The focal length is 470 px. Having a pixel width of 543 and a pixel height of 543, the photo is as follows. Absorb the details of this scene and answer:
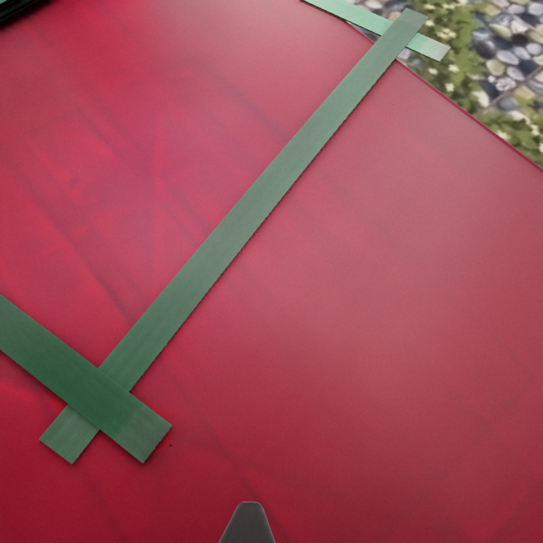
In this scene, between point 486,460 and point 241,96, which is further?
point 241,96

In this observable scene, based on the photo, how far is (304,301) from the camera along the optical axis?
19.3cm

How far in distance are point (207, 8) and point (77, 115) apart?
107 millimetres

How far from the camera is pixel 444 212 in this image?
219 mm

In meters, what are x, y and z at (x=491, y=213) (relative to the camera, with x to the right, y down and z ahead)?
(0.103, -0.027, 0.220)

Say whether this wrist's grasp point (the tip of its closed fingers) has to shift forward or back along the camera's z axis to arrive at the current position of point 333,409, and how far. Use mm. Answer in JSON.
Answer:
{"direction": "forward", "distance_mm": 73}

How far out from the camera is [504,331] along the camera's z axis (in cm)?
19.3

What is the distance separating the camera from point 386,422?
17.3 centimetres

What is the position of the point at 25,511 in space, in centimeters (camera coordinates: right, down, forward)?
(-8.0, 7.8, 15.3)

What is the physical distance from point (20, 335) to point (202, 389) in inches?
2.82

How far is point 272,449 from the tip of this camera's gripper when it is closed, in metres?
0.07

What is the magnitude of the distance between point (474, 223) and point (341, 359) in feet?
0.31

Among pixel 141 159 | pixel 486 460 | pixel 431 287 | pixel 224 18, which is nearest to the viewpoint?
pixel 486 460

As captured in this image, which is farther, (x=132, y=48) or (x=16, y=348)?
(x=132, y=48)

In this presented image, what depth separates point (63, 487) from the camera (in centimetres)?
15.6

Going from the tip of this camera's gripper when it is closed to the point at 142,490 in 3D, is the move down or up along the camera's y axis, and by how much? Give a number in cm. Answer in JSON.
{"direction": "down", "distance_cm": 1.9}

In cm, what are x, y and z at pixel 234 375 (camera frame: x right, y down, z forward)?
(-1.4, 3.9, 17.7)

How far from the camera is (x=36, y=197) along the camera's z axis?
20.9cm

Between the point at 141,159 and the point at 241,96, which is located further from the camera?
the point at 241,96

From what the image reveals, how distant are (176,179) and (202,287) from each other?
0.06 metres

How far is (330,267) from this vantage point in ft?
0.66

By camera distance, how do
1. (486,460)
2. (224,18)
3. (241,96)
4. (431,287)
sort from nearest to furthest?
(486,460) → (431,287) → (241,96) → (224,18)

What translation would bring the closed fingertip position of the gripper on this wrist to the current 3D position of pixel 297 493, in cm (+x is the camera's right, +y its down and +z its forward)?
(1.3, 2.1, 5.9)

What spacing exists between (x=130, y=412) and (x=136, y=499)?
0.03 metres

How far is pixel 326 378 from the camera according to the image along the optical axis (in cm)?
17.9

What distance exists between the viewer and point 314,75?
0.26 meters

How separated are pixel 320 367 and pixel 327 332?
0.048 feet
